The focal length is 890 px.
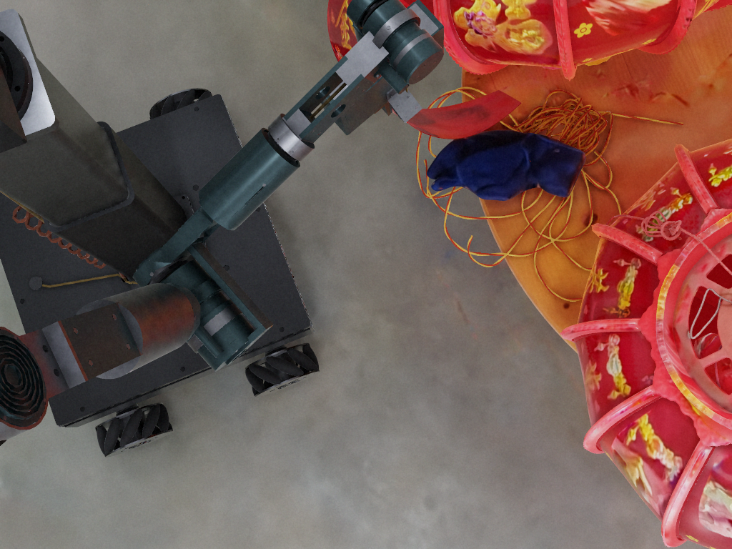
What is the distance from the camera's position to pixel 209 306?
90.3cm

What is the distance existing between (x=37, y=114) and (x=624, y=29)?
0.699 m

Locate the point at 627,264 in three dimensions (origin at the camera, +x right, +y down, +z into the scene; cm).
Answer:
(33.9, -1.3, 115.8)

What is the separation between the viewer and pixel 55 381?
633mm

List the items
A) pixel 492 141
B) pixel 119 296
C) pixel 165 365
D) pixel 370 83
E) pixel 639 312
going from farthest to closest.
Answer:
pixel 165 365
pixel 492 141
pixel 639 312
pixel 370 83
pixel 119 296

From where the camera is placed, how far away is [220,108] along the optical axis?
6.323 feet

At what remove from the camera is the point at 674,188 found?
1.140 meters

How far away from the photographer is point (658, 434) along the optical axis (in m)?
1.080

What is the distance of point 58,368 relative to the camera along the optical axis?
2.108 ft

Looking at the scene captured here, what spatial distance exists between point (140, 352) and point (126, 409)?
51.39 inches

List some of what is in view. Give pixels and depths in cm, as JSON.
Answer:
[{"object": "tangled red yellow string", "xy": [586, 130], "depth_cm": 141.3}, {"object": "dark blue cloth", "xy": [499, 153], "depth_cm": 136.2}, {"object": "thin curved red strip", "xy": [450, 124], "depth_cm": 124.4}]

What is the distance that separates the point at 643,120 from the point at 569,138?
130 millimetres

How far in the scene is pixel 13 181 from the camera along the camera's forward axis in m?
1.118

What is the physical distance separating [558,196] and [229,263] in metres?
0.762

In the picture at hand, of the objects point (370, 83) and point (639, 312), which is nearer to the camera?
point (370, 83)

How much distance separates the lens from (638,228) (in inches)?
45.38

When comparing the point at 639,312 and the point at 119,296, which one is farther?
the point at 639,312

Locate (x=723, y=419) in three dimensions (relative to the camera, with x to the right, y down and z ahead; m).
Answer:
(0.394, 0.159, 0.982)
